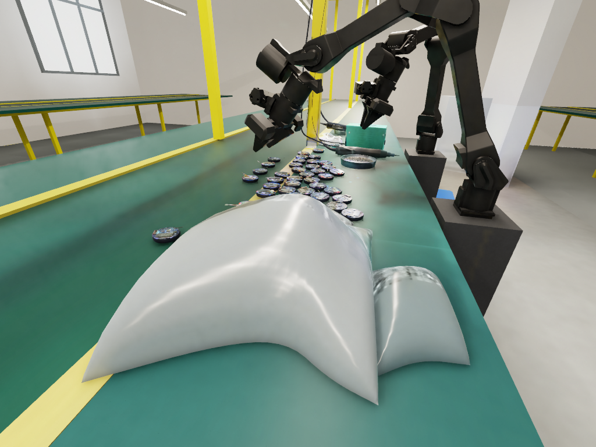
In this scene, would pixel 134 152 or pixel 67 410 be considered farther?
pixel 134 152

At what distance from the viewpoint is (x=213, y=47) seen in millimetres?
1131

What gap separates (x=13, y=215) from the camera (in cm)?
54.7

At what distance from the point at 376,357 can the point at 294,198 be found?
0.708 ft

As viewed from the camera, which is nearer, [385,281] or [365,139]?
[385,281]

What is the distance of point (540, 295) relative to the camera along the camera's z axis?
1436 millimetres

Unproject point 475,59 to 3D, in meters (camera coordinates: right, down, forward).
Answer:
(0.311, -0.288, 0.472)

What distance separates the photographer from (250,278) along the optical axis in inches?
10.70

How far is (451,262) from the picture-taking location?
421 millimetres

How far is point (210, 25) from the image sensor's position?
1093 millimetres

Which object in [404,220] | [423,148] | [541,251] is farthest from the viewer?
[541,251]

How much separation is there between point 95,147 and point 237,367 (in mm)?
1202

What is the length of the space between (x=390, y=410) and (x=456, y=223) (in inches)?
17.06

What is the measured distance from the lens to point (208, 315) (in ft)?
0.864

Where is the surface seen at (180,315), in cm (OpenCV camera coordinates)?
(-11.2, 8.7, 25.6)

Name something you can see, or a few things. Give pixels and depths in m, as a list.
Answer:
- round electronic disc (166, 233): 0.470 m
- translucent plastic bag (293, 242): 0.298 m
- round metal tray (361, 165): 0.867 m

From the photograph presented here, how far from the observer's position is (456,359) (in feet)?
0.866

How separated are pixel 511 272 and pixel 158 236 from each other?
75.47 inches
